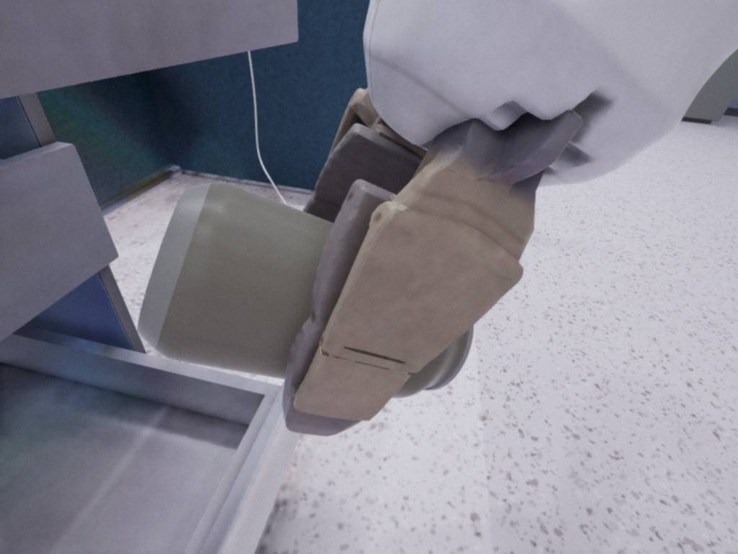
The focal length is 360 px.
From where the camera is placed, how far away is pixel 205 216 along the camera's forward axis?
0.357 ft

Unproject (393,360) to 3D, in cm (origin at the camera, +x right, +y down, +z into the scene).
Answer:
(0.8, 2.6, 11.2)

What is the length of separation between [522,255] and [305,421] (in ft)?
4.038

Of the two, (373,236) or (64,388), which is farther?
(64,388)

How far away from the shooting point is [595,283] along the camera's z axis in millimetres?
1130

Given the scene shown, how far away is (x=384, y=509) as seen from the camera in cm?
57.8

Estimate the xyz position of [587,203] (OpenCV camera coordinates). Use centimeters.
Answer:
(96.7, -32.5, 161.9)

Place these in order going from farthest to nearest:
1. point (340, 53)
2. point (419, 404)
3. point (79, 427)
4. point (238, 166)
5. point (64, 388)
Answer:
point (238, 166) → point (340, 53) → point (419, 404) → point (64, 388) → point (79, 427)

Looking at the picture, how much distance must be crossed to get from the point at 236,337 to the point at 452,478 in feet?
2.081

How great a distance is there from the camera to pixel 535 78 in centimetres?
6.6

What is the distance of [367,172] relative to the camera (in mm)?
141

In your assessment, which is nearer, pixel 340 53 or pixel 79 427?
pixel 79 427

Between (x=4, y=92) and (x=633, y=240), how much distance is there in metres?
1.686

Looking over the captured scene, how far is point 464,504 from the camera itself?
593 millimetres

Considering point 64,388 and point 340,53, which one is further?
point 340,53

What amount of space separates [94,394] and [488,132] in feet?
2.149

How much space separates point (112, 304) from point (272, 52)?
106.6 cm

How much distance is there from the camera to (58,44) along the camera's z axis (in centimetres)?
10.7

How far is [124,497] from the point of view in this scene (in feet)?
1.414

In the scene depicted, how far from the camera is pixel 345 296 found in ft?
0.298

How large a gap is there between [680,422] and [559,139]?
967mm

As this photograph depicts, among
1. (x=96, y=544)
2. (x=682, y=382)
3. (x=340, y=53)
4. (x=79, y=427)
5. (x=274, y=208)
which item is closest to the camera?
(x=274, y=208)

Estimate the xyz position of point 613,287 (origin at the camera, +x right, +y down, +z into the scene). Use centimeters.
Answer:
(75.1, 3.2, 111.9)
